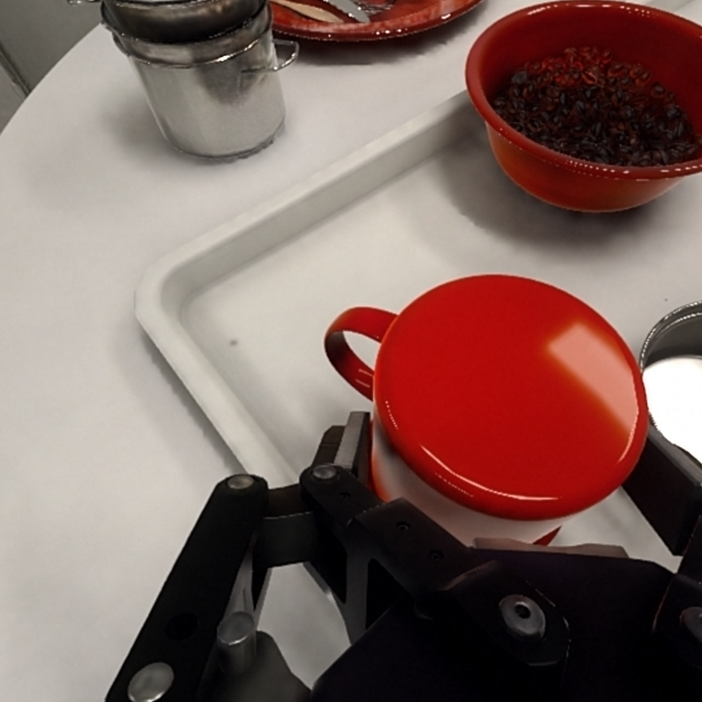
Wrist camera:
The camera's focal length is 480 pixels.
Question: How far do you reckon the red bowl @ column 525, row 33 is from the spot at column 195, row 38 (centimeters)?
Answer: 20.0cm

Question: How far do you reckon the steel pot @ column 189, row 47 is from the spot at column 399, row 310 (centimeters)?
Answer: 18.3cm

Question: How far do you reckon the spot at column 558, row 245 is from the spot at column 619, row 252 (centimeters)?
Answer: 3.6cm

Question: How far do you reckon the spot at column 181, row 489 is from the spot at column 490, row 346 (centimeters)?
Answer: 16.4cm

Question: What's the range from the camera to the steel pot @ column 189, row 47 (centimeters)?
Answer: 27.6cm

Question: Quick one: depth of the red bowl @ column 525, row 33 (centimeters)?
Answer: 30.8cm

